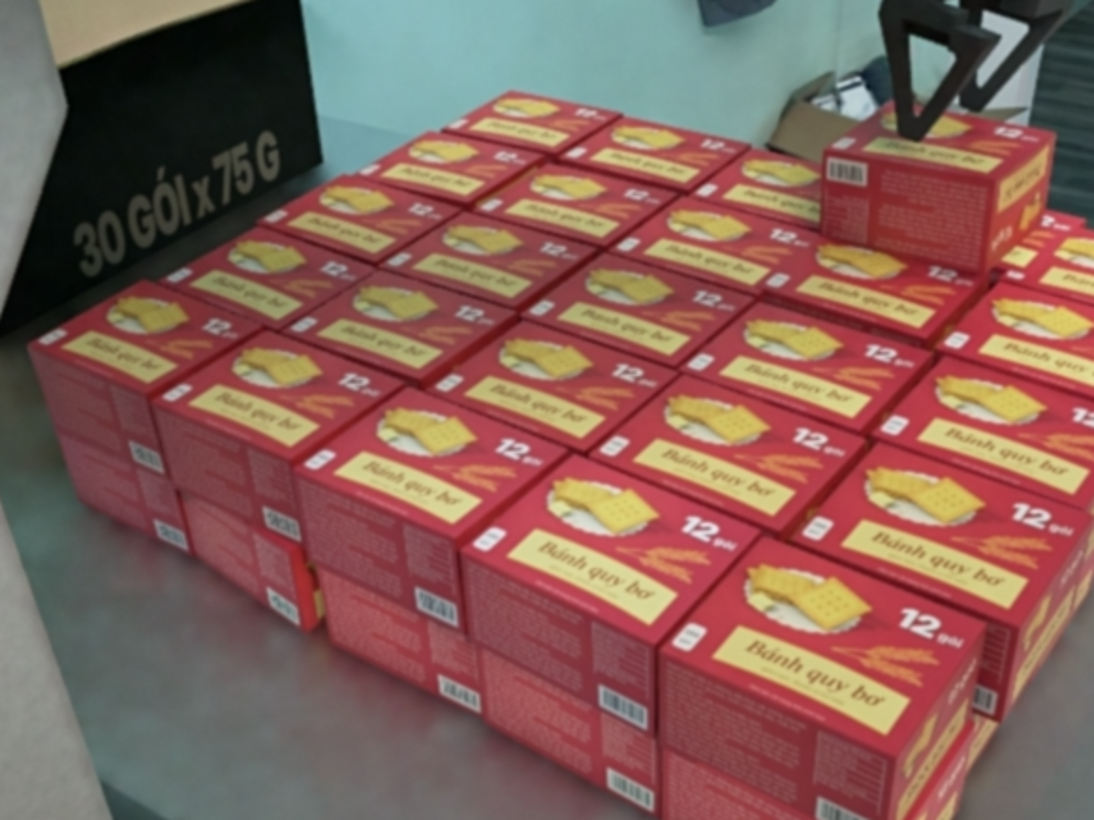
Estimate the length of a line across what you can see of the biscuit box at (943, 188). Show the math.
True span ~ 14.4 cm
Edges: (821, 165), (1044, 208)
Span in pixels = sqrt((1044 - 821)**2 + (208 - 165)**2) = 227 px
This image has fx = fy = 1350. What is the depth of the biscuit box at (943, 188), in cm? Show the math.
Depth = focal length * true span / span in pixels = 1350 * 14.4 / 227 = 85.6 cm
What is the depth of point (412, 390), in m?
0.743
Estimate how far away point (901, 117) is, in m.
0.792
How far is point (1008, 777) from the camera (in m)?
0.658
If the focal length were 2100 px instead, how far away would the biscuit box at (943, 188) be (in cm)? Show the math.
Depth = focal length * true span / span in pixels = 2100 * 14.4 / 227 = 133.2 cm
